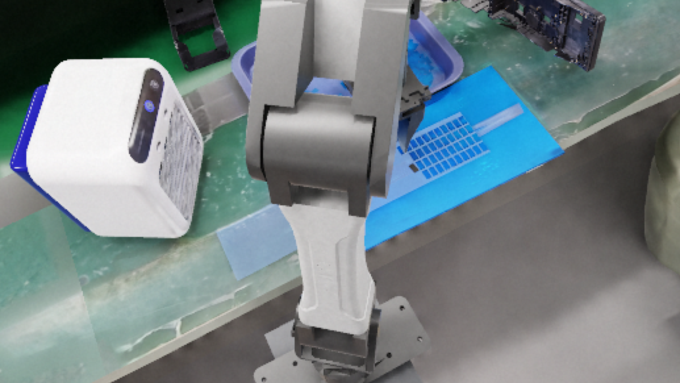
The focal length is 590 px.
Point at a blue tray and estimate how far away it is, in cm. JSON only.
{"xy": [442, 51], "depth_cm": 83.4}
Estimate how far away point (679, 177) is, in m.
1.012
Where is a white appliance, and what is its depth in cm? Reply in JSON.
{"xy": [117, 125], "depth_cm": 61.9}
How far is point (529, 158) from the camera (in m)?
0.762
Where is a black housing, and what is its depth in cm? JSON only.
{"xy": [203, 13], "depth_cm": 94.3}
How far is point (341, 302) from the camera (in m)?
0.502
